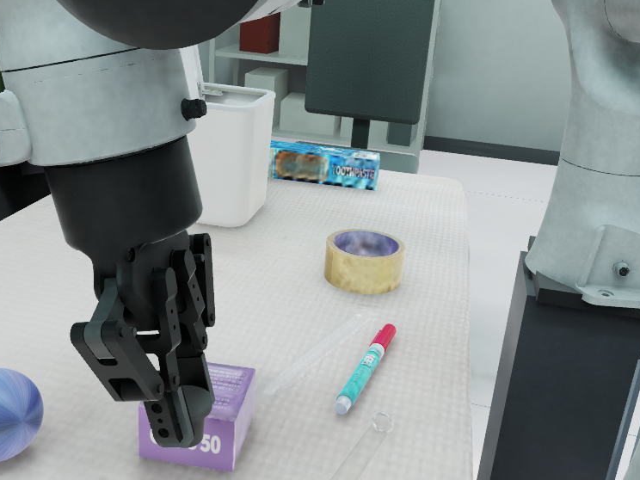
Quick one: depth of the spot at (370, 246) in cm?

roughly 85.1 cm

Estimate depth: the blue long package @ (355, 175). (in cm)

roughly 112.9 cm

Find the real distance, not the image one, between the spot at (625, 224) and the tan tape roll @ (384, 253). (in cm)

roughly 27.1 cm

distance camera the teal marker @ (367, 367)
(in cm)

roughly 62.0 cm

